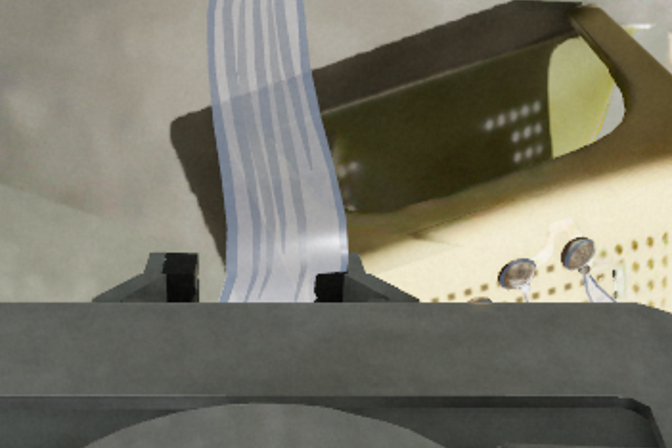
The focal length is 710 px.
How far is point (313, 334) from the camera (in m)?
0.15
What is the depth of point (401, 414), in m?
0.13
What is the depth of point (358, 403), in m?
0.13
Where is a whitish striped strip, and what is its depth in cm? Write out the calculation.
Location: (291, 184)
Edge pixels: (210, 103), (317, 98)
Span in the image = sqrt((317 - 210)^2 + (103 - 98)^2) = 107 px
Physical span ≈ 2.9 cm
Depth = focal length * physical span / span in the image = 710 * 2.9 / 107 = 19.2 cm
